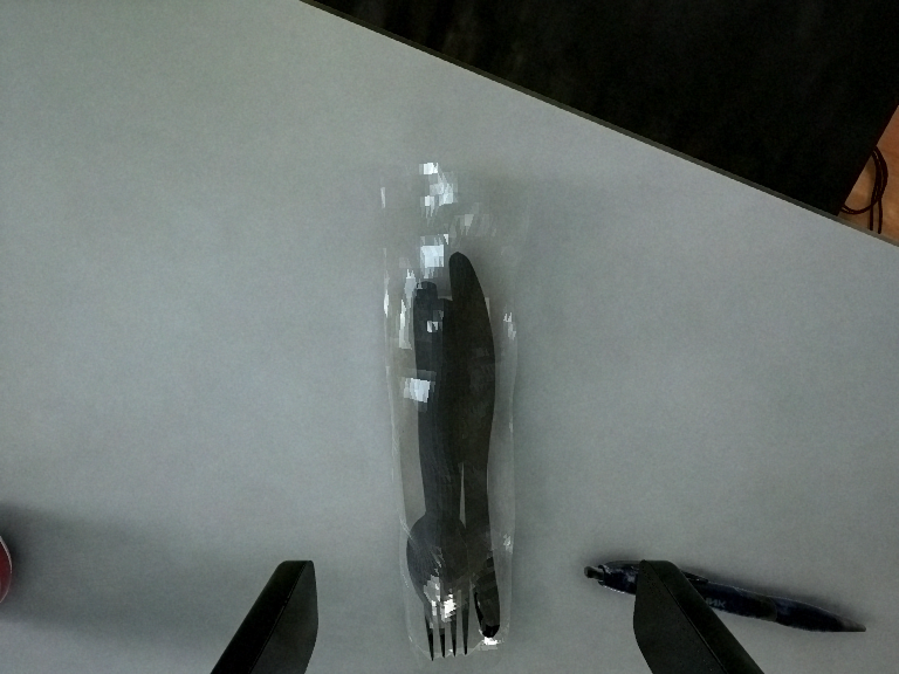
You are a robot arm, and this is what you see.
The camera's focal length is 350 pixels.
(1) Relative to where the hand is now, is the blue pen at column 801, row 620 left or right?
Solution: right
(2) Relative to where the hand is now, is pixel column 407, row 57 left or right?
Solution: left
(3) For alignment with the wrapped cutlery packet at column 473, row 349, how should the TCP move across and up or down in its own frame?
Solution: 0.3 centimeters to the right, 4.7 centimeters up
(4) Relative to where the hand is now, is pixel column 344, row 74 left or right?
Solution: left
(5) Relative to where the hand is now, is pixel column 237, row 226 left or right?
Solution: left
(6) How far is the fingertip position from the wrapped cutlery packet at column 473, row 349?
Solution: 6.7 centimeters
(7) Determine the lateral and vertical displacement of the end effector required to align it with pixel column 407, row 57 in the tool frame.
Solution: 2.2 centimeters to the left, 15.7 centimeters up
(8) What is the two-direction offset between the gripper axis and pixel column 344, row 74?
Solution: 4.6 centimeters to the left, 15.1 centimeters up
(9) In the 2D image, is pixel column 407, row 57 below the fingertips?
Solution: no
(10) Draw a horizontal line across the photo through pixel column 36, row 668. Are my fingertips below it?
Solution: no
